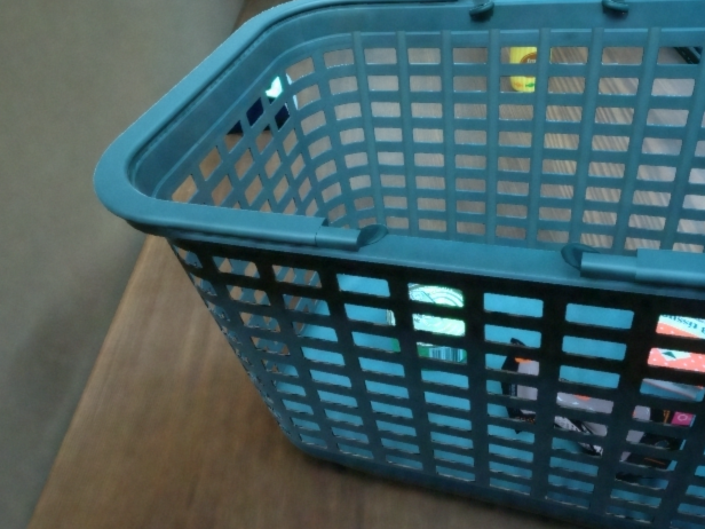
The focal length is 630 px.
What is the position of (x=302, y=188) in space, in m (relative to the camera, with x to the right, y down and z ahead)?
(-0.064, -0.098, 0.818)

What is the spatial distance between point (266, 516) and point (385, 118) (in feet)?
1.108

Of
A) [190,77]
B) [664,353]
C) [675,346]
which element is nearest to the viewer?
[675,346]

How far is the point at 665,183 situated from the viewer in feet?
1.631

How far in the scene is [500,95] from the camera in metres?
0.500

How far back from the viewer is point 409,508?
0.467 meters

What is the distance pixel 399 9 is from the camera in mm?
486

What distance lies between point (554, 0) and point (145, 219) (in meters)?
0.326

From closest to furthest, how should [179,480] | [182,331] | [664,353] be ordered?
[664,353] < [179,480] < [182,331]

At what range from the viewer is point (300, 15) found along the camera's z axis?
503 mm

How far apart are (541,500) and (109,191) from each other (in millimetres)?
326

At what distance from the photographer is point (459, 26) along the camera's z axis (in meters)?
0.479

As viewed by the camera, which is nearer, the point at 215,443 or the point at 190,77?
the point at 190,77

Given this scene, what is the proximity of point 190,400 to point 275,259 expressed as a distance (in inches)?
12.14

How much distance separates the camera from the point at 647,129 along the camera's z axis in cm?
47.8

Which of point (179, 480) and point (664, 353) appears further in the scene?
point (179, 480)

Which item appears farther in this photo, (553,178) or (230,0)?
(230,0)

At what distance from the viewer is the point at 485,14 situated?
46.7 centimetres

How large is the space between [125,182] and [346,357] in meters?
0.153

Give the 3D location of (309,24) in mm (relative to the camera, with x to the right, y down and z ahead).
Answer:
(-34, -191, 507)

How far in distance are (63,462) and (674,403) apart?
48.3cm

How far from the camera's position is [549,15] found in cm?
45.4

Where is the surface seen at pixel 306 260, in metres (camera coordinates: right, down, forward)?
(-0.023, -0.002, 0.309)
